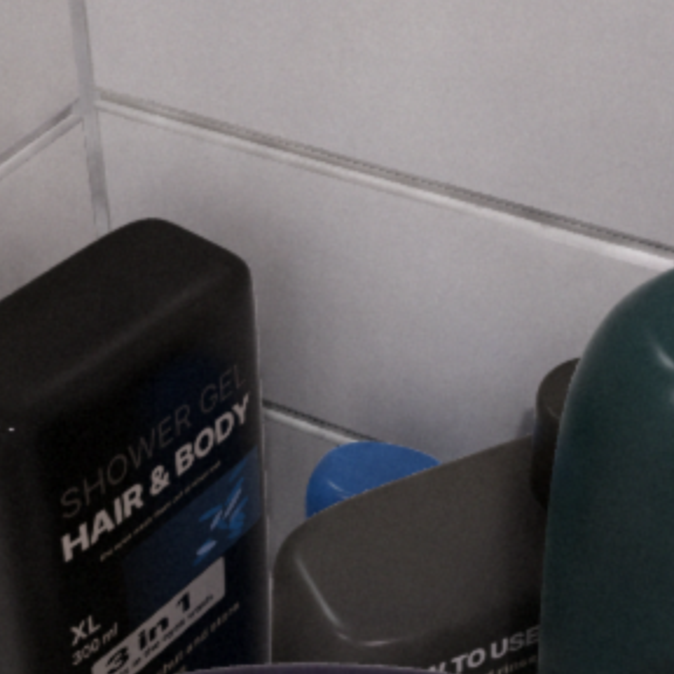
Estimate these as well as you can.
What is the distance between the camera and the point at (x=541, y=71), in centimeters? about 27.5 cm
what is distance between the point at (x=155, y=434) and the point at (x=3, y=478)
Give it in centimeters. about 3.4 cm
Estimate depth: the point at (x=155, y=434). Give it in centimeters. about 29.9 cm
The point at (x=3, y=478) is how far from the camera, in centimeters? about 27.7 cm
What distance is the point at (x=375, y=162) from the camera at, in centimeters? about 30.7 cm
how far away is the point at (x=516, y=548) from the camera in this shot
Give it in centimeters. about 28.1 cm
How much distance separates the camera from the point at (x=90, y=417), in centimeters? about 28.2 cm
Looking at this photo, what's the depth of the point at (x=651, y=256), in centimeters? about 28.7 cm
